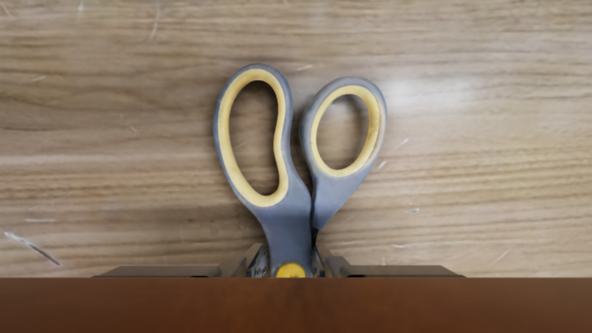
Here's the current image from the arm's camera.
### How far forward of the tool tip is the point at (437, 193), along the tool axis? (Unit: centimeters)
0.6cm

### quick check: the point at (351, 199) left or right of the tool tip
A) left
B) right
B

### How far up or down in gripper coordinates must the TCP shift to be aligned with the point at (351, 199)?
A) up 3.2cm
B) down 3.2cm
A

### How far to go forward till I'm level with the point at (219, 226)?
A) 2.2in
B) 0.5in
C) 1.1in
B

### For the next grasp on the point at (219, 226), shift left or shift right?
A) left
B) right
A

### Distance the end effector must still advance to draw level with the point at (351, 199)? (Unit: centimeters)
0.7cm

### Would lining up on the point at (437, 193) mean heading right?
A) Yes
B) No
A

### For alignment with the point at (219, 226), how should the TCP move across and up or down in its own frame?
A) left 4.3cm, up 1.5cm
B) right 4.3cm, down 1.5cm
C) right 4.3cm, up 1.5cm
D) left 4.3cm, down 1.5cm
A

